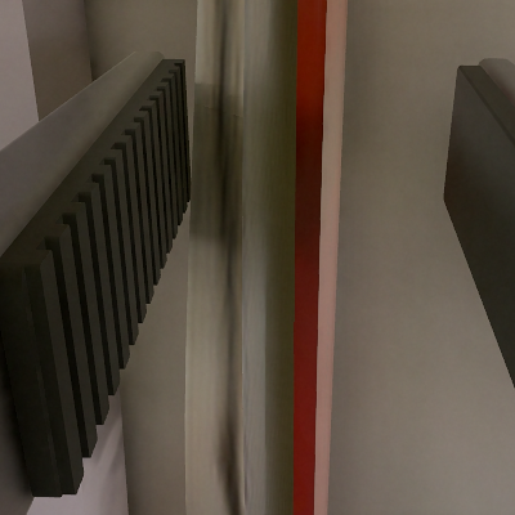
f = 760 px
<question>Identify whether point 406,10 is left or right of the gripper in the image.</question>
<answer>right</answer>
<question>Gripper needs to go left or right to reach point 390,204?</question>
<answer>right</answer>
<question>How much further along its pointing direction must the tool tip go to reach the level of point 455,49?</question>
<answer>around 3.3 centimeters</answer>
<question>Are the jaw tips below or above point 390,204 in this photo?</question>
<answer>above</answer>
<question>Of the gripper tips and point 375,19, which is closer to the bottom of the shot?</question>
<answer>the gripper tips</answer>
